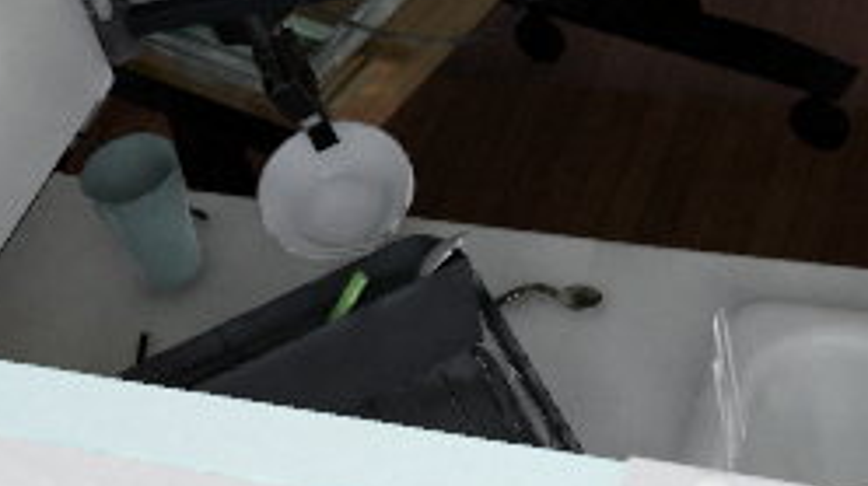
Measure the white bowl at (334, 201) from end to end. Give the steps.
Real span ~ 13.3 cm
Endpoints: (280, 244), (388, 136)
Span in the image = sqrt((388 - 280)**2 + (244 - 136)**2) = 153 px
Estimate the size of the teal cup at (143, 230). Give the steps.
Real span ~ 14.4 cm
Endpoints: (120, 136), (158, 289)
Span in the image = sqrt((158 - 120)**2 + (289 - 136)**2) = 158 px
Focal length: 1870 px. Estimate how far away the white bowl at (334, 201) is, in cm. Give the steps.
Distance = focal length * real span / span in the image = 1870 * 13.3 / 153 = 162.6 cm
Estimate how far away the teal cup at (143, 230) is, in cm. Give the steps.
Distance = focal length * real span / span in the image = 1870 * 14.4 / 158 = 170.4 cm
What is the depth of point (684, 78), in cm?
313.4
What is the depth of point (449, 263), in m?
1.448
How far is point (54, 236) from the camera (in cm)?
179.4
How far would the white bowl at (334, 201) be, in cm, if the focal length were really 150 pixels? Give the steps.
Distance = focal length * real span / span in the image = 150 * 13.3 / 153 = 13.0 cm
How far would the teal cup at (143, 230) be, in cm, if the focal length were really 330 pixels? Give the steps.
Distance = focal length * real span / span in the image = 330 * 14.4 / 158 = 30.1 cm
